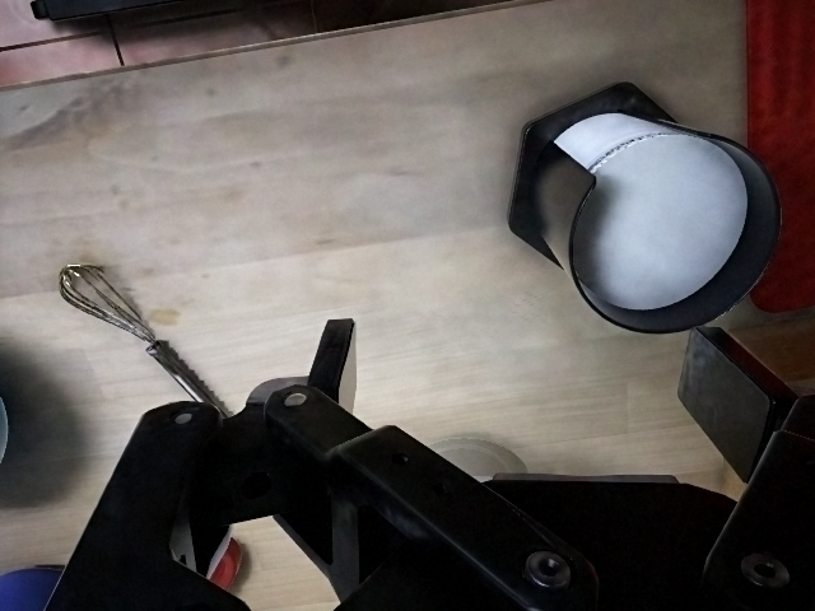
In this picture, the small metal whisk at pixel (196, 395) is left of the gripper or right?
left
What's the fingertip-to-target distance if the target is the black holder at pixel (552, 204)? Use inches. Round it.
3 in.
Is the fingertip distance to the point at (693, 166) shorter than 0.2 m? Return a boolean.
true
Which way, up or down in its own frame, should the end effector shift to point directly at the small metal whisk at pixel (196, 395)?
It's down.
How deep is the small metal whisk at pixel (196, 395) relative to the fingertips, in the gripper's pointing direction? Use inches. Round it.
I'd say 5 in.
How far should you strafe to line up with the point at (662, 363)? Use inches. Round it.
4 in right or so.
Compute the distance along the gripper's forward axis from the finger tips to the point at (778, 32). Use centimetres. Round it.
About 12 cm along the axis.
